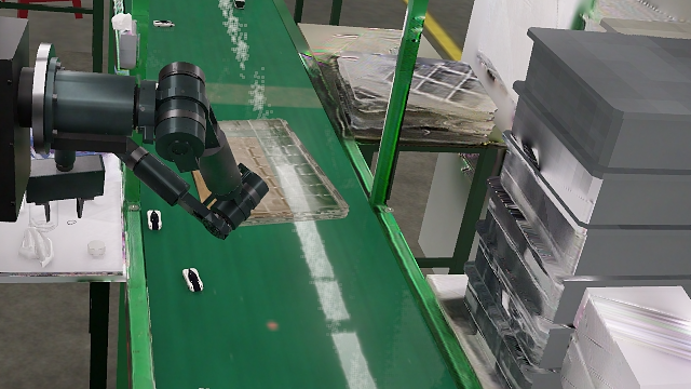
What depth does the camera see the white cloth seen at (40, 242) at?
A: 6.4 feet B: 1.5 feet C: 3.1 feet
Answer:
A
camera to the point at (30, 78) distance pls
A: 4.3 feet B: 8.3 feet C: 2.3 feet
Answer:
A
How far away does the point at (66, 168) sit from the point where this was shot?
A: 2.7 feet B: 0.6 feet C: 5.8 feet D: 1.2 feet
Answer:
C
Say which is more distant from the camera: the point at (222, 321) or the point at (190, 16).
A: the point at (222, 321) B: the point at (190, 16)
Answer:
B
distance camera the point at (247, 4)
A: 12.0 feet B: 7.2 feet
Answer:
A
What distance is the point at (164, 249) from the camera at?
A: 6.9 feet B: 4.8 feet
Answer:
A
